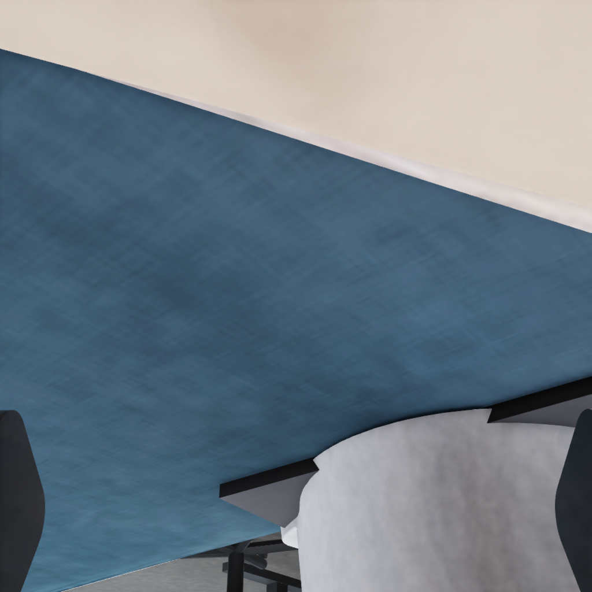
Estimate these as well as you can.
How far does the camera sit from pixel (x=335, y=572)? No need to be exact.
~26cm.
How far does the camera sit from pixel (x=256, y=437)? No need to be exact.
~26cm.
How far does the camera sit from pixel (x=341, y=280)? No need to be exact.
~18cm.
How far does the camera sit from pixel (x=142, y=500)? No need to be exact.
~31cm.
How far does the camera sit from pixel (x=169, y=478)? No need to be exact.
~29cm.
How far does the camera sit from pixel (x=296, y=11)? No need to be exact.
~11cm.
